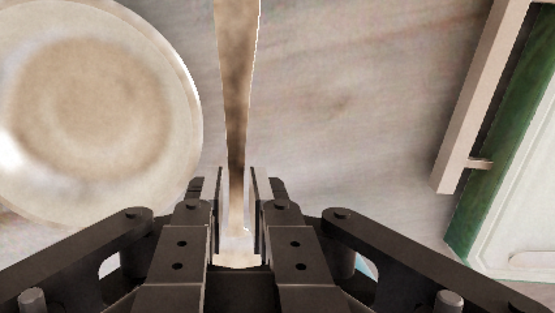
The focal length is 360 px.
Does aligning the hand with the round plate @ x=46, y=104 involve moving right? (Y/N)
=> N
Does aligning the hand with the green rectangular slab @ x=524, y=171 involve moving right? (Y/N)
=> Y
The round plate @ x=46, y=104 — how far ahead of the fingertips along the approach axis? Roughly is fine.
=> Around 0.08 m forward.
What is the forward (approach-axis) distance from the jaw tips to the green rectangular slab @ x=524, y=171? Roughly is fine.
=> Approximately 0.07 m.
